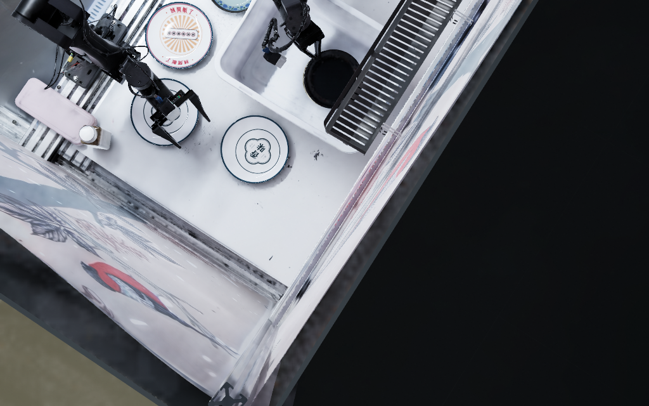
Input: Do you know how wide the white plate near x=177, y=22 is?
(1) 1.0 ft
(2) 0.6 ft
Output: (2)
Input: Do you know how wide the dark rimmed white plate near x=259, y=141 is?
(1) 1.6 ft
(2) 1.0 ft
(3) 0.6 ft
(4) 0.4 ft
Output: (3)
